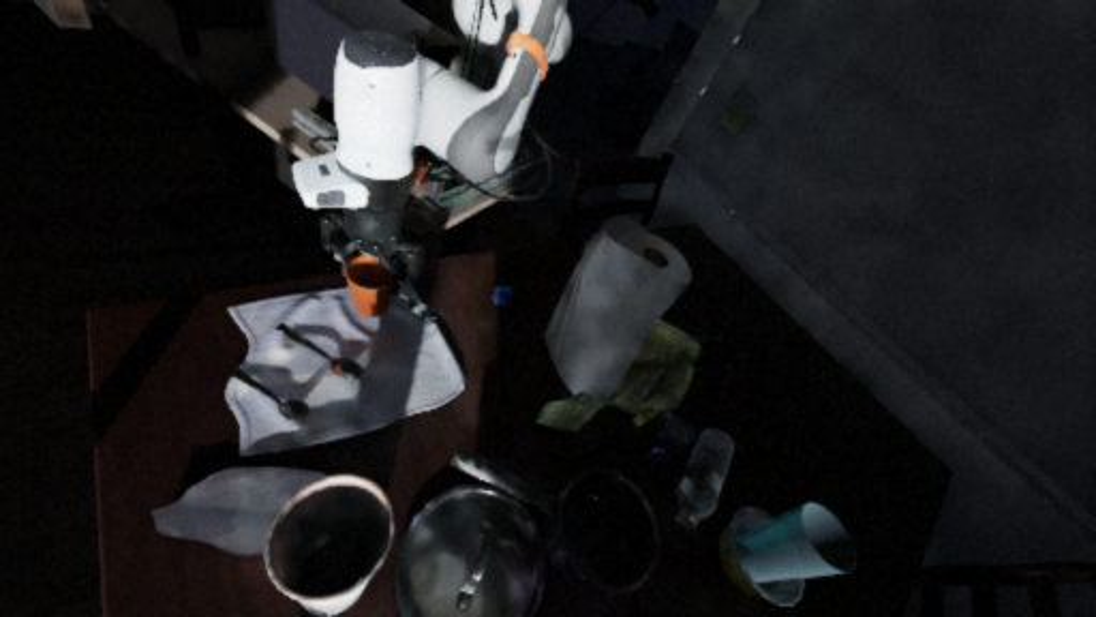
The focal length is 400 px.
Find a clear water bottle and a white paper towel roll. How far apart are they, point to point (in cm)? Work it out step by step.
Clear water bottle: at (696, 493), depth ≈ 65.2 cm
White paper towel roll: at (602, 320), depth ≈ 64.2 cm
Gap in the image plane ≈ 32.0 cm
Depth gap = 65.2 - 64.2 = 1.0 cm
Straight-line distance = √(gap in the image plane² + depth gap²) = √(32.0² + 1.0²) = 32.0 cm
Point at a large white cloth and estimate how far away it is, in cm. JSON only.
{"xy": [418, 356], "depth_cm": 69.3}
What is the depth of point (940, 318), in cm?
101.4
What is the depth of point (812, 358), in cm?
115.0
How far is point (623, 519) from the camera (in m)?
0.62
